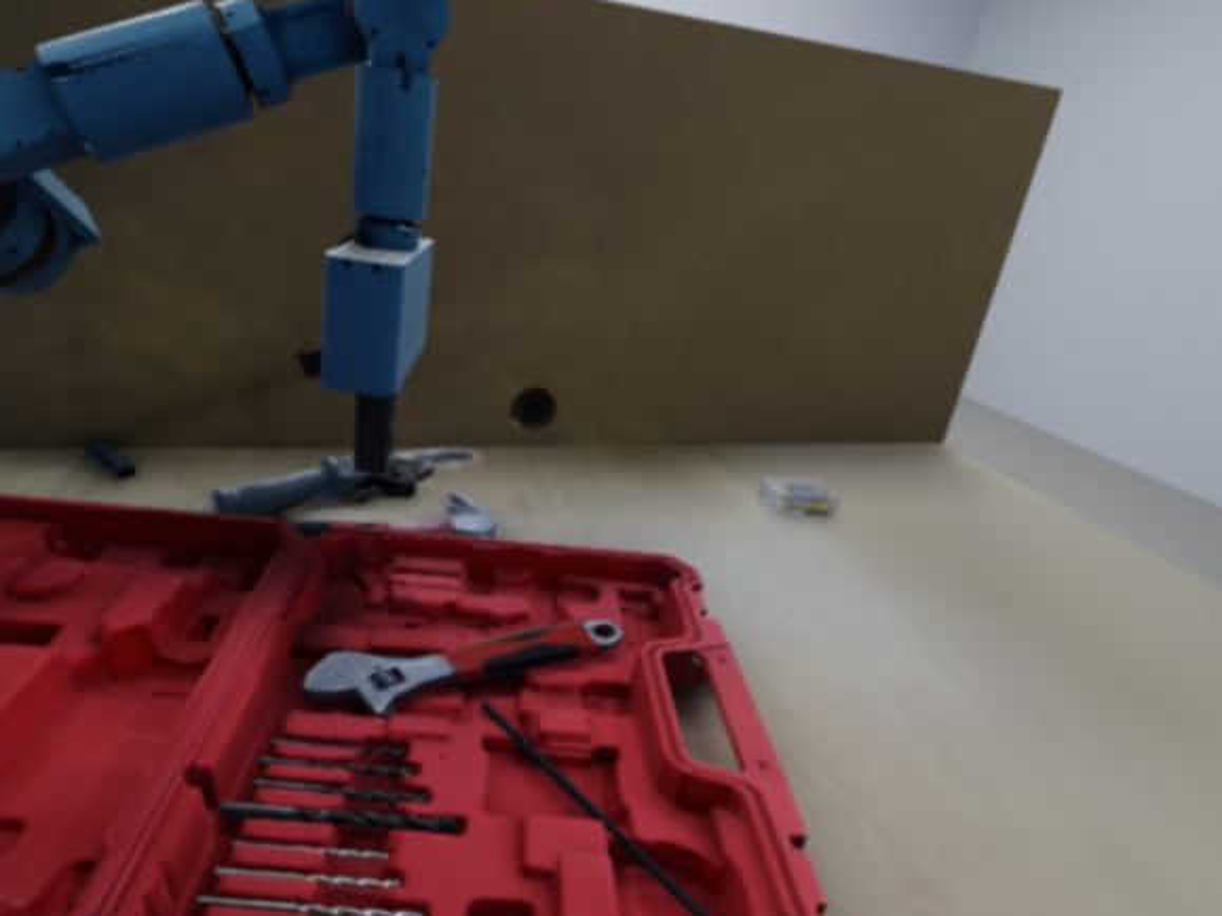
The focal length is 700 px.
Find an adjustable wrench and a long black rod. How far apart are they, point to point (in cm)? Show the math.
Adjustable wrench: at (554, 640), depth ≈ 43.1 cm
Long black rod: at (629, 849), depth ≈ 32.4 cm
Gap across the image ≈ 7.3 cm
Depth gap = 43.1 - 32.4 = 10.7 cm
Straight-line distance = √(gap across the image² + depth gap²) = √(7.3² + 10.7²) = 13.0 cm
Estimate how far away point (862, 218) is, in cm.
81.3
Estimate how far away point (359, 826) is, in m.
0.32
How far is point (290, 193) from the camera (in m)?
0.64
